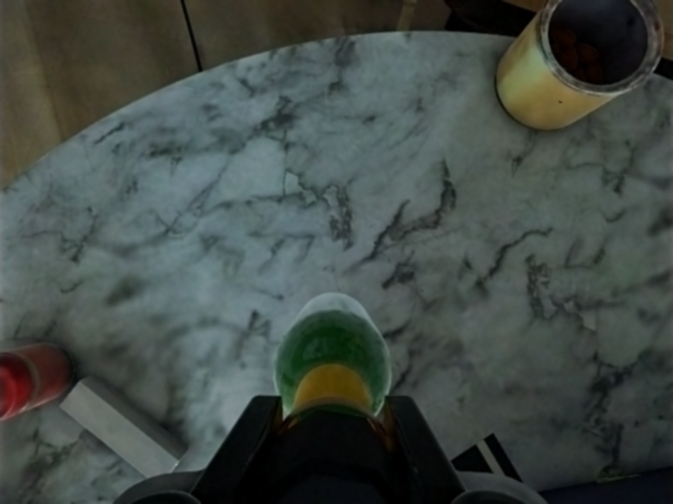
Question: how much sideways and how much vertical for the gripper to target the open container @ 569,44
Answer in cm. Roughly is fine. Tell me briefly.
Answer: 19 cm right and 21 cm up, roughly.

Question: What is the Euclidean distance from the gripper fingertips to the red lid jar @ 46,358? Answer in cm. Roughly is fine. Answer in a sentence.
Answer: The red lid jar @ 46,358 is 27 cm away.

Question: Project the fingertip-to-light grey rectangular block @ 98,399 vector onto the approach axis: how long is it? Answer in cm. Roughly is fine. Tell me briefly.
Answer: The light grey rectangular block: 17 cm.

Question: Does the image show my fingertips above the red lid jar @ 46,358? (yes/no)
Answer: No.

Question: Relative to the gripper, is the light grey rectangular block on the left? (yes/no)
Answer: yes

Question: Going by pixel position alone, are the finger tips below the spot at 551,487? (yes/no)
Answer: No.

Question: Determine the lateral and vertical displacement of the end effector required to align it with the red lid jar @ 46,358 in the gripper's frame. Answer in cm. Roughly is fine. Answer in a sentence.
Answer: Move 21 cm left and 3 cm down.

